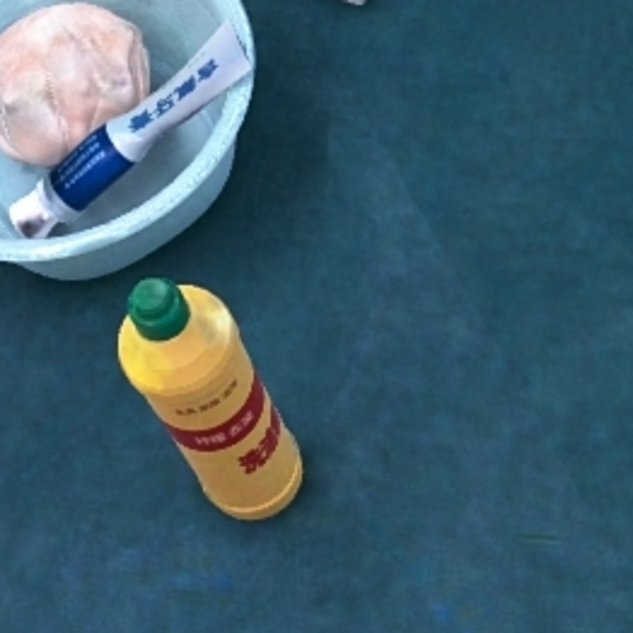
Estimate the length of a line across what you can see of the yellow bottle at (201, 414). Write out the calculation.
Real size ≈ 5.8 cm
Opposite edges: (169, 434), (260, 380)
Size in the image = √((260 - 169)² + (434 - 380)²) = 106 px
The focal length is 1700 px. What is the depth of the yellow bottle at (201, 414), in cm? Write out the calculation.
Distance = focal length × real size / size in the image = 1700 × 5.8 / 106 = 93.0 cm
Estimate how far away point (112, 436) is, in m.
1.084
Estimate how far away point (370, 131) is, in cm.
115.0
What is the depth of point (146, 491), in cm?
106.0
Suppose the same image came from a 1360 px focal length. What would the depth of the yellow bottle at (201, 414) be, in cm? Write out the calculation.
Distance = focal length × real size / size in the image = 1360 × 5.8 / 106 = 74.4 cm
